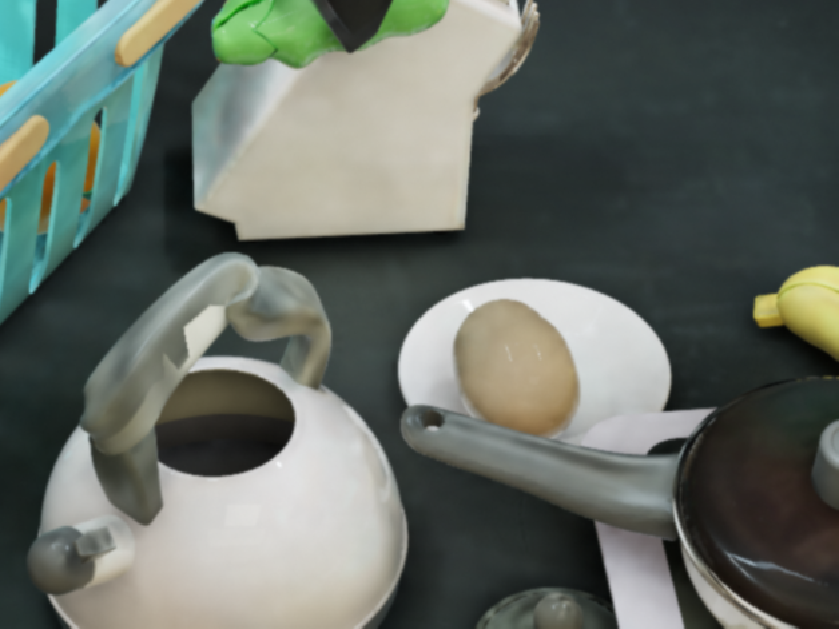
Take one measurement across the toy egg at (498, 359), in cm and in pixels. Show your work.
Real span ≈ 4.8 cm
Opposite edges: (452, 347), (581, 383)
Span in pixels = √((581 - 452)² + (383 - 347)²) = 134 px
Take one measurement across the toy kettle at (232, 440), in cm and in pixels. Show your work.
Real span ≈ 10.4 cm
Opposite edges: (68, 440), (378, 440)
Span in pixels = 378 - 68 = 310 px
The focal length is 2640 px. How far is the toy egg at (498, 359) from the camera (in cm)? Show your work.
Depth = focal length · real span / span in pixels = 2640 · 4.8 / 134 = 94.6 cm
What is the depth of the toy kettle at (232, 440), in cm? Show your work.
Depth = focal length · real span / span in pixels = 2640 · 10.4 / 310 = 88.6 cm
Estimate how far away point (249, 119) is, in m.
1.023
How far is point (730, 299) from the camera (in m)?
1.022
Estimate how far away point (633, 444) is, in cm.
91.1
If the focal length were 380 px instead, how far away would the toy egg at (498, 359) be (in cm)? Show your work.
Depth = focal length · real span / span in pixels = 380 · 4.8 / 134 = 13.6 cm
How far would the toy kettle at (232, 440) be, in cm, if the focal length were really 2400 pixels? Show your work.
Depth = focal length · real span / span in pixels = 2400 · 10.4 / 310 = 80.5 cm
